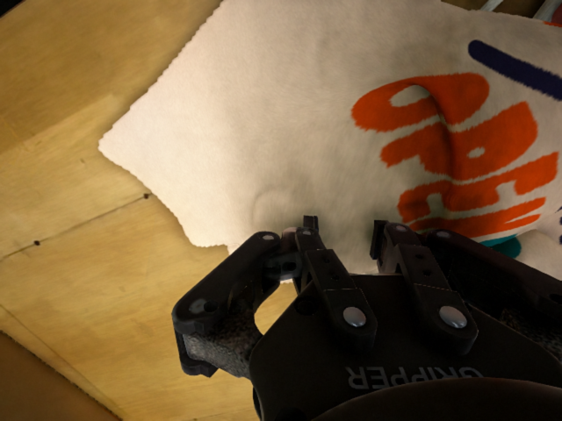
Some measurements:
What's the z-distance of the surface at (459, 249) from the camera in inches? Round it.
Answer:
4
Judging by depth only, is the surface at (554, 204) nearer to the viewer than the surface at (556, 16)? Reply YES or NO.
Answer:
YES
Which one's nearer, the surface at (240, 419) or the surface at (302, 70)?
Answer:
surface at (302, 70)
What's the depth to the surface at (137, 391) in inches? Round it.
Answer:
13
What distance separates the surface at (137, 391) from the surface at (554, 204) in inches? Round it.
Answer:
18
